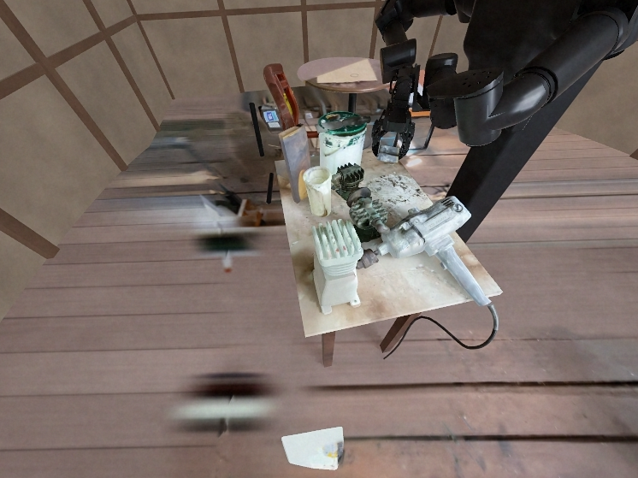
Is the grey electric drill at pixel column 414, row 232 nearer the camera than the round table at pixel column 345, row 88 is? Yes
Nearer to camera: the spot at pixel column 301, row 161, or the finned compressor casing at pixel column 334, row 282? The finned compressor casing at pixel column 334, row 282
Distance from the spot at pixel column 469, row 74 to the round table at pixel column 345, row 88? 235.4 centimeters
